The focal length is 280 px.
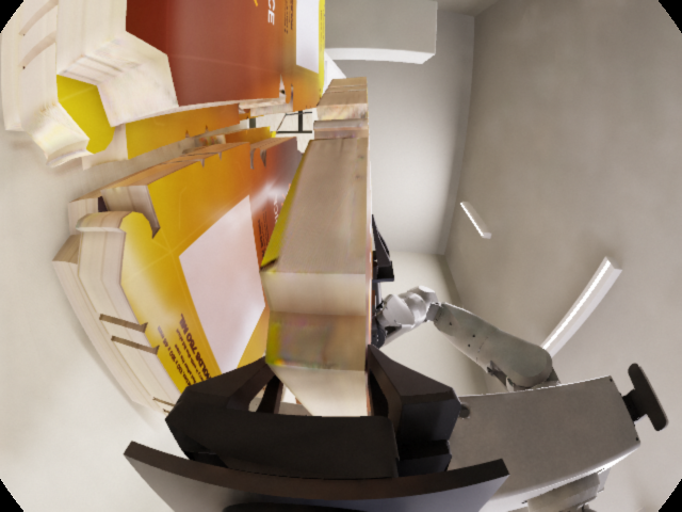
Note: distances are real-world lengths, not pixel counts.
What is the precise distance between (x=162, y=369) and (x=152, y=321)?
0.113 ft

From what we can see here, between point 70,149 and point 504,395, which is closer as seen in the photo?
point 70,149

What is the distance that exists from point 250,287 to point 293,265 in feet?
0.593

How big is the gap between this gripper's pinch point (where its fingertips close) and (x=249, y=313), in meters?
0.150

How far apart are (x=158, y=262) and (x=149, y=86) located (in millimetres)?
93

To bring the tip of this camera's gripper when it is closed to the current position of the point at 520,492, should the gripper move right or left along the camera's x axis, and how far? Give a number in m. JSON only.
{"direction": "right", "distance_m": 0.256}

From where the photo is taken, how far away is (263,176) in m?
0.288

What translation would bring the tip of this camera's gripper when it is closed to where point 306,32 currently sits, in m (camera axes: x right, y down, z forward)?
(-0.030, -0.305, 0.089)

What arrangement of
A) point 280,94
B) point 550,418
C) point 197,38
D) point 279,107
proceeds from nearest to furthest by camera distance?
point 197,38 → point 280,94 → point 279,107 → point 550,418

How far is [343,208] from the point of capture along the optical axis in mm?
137

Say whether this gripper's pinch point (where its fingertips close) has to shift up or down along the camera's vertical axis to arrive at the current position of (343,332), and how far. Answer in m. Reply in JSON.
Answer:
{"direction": "up", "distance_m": 0.024}

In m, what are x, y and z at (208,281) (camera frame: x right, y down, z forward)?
(-0.098, 0.019, 0.192)

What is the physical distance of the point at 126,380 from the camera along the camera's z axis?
16.4 cm

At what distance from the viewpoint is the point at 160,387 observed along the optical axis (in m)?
0.152

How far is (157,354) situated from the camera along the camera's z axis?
5.14 inches

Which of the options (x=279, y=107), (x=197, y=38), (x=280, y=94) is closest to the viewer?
(x=197, y=38)

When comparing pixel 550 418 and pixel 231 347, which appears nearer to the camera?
pixel 231 347

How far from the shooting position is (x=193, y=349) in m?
0.170

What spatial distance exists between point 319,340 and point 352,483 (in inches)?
2.75

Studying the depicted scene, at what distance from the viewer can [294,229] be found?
13.0 centimetres

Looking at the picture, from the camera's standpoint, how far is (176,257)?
0.151 metres

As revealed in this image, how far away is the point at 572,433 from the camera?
11.12 inches

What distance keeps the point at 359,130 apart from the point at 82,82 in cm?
19.6

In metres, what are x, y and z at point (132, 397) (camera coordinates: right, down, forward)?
(-0.186, 0.126, 0.179)

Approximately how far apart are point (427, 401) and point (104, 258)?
154 millimetres

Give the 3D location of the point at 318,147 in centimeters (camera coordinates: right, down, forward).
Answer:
(-1.7, -7.8, 19.2)

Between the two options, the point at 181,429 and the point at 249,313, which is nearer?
the point at 181,429
